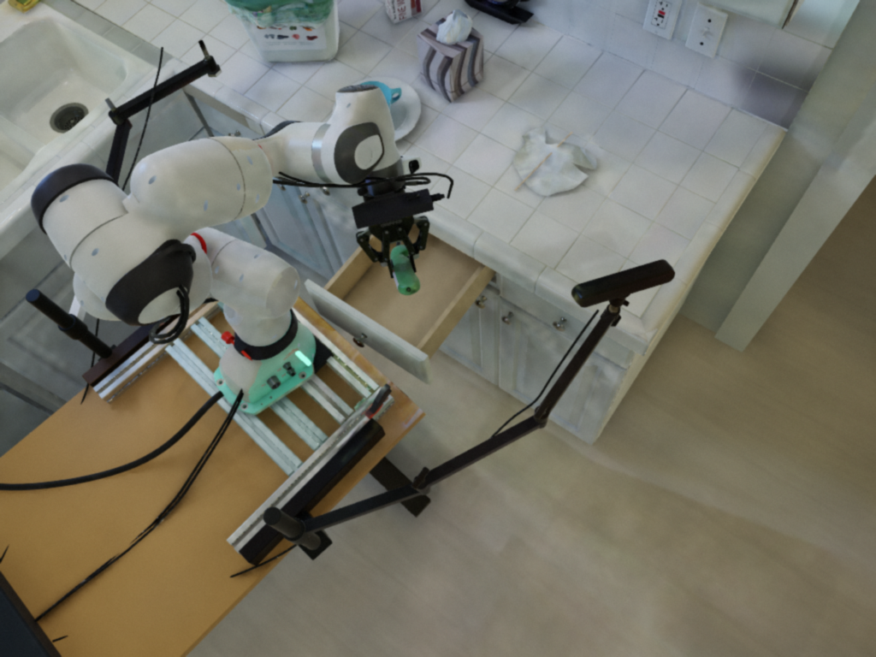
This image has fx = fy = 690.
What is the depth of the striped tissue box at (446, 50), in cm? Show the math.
True size ≈ 16.9 cm
Edge pixels: (429, 27), (473, 86)
Size in the image = sqrt((473 - 429)^2 + (86 - 27)^2) = 74 px
Depth = focal length * true size / size in the image = 690 * 16.9 / 74 = 157.6 cm
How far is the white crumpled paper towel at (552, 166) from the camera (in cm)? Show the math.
True size ≈ 16.2 cm
Edge pixels: (519, 150), (582, 181)
Size in the image = sqrt((582 - 519)^2 + (181 - 150)^2) = 70 px
Depth = focal length * true size / size in the image = 690 * 16.2 / 70 = 159.7 cm
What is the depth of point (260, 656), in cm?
201.3
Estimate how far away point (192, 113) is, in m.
1.896
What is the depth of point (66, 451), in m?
1.457
